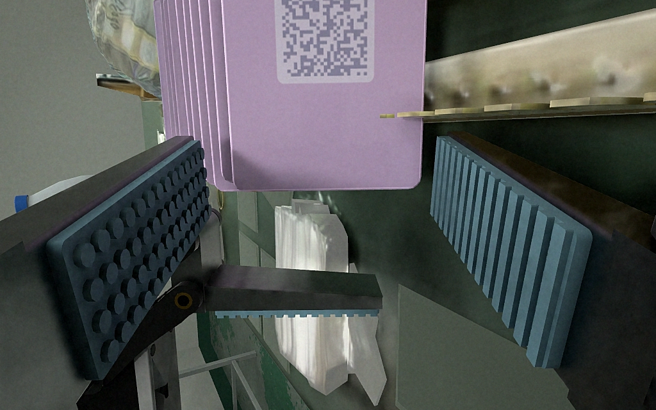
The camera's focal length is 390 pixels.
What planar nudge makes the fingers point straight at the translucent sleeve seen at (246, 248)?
Left 76 mm; down 155 mm

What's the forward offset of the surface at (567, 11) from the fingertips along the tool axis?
12 mm

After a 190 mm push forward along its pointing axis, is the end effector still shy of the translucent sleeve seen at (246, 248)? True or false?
True

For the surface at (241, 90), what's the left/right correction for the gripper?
Left 22 mm

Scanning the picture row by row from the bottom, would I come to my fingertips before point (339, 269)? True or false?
False

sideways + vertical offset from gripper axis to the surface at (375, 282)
Right 21 mm; down 52 mm

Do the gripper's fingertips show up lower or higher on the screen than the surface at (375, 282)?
Higher

